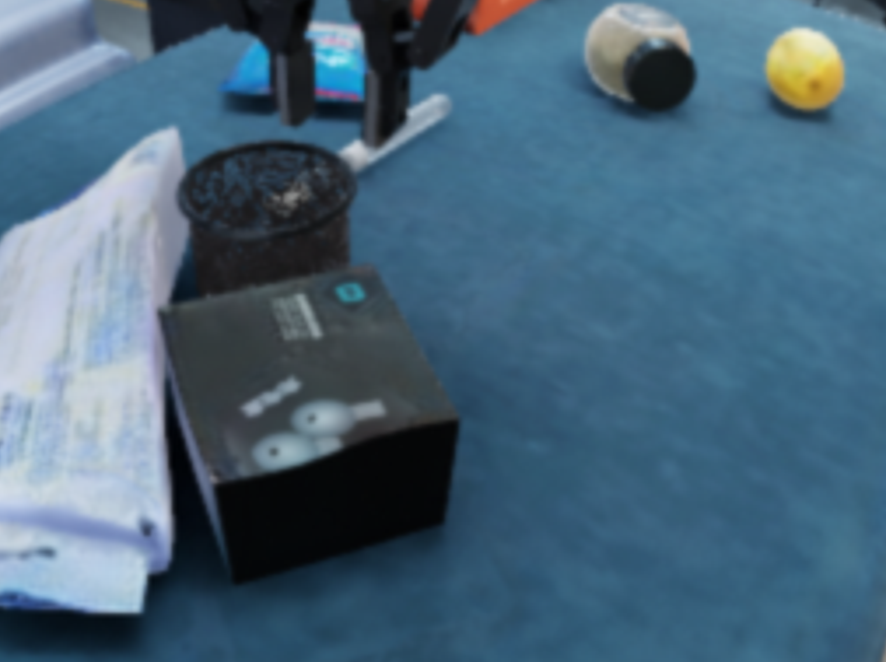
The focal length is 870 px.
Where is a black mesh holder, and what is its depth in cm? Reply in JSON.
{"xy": [225, 281], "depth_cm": 42.6}
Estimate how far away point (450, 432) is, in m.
0.337
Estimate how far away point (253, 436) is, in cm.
32.6
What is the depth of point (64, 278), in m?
0.400
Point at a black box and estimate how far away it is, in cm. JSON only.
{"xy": [264, 394], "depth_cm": 34.2}
